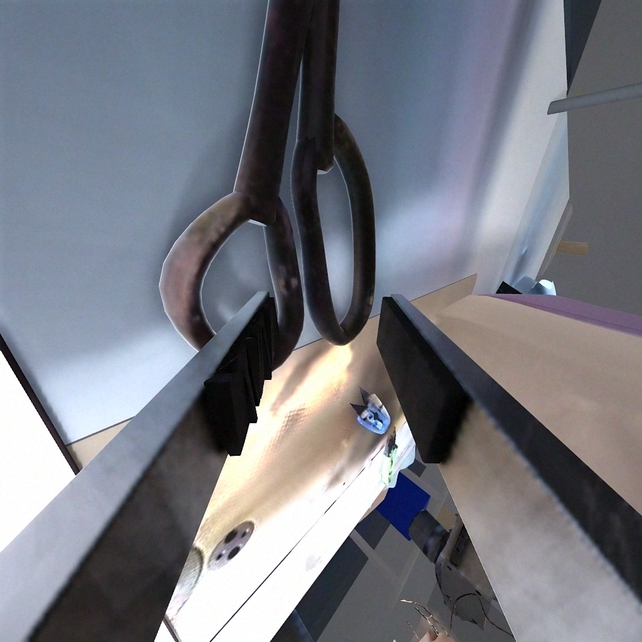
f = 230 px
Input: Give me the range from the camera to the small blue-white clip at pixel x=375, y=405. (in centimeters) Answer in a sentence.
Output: Measured from the camera, the small blue-white clip at pixel x=375, y=405 is 18.8 cm away.
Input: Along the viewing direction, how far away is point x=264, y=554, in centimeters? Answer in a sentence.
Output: From the viewpoint of this photo, point x=264, y=554 is 15.2 cm away.
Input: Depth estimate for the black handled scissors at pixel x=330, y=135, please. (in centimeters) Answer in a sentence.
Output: By my estimate, the black handled scissors at pixel x=330, y=135 are 7.4 cm from the camera.
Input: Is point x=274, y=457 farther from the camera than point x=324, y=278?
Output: Yes
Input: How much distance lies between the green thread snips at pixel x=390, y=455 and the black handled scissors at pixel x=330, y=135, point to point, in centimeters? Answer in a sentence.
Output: The green thread snips at pixel x=390, y=455 and the black handled scissors at pixel x=330, y=135 are 30.0 cm apart.
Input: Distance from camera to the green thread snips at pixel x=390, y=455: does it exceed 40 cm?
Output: No
